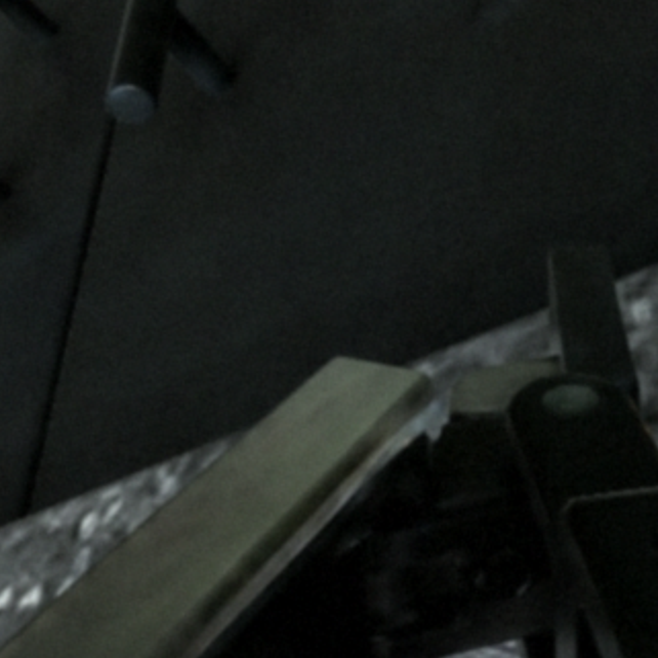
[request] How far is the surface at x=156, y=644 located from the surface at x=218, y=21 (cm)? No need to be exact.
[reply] 31
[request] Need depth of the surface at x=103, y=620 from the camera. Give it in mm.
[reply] 95
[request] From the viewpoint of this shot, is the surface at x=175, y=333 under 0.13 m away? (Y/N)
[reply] N.
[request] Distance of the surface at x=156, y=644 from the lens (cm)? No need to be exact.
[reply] 9
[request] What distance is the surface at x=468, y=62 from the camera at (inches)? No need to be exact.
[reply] 12
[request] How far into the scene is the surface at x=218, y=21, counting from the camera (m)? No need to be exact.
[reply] 0.39
